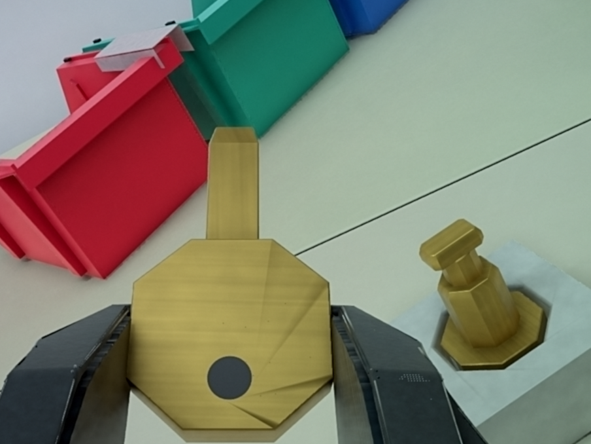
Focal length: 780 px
**Question:** To center the gripper on the red bin at (58,210), go left or right?
**Answer:** Left

**Question:** Distance from the jaw tips to the red bin at (58,210) along the approach axis (metres)?
**Answer:** About 0.239 m

